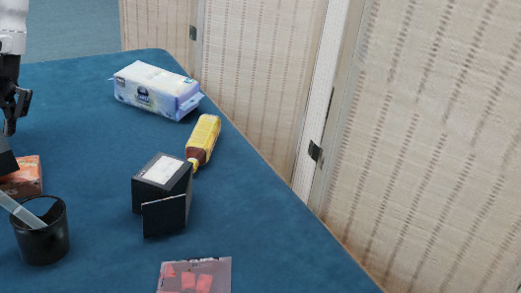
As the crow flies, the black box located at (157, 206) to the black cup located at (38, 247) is 20.6cm.
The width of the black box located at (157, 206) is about 12.3cm.
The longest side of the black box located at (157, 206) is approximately 17.5cm.
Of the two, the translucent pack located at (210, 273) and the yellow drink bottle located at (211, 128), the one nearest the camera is the translucent pack.
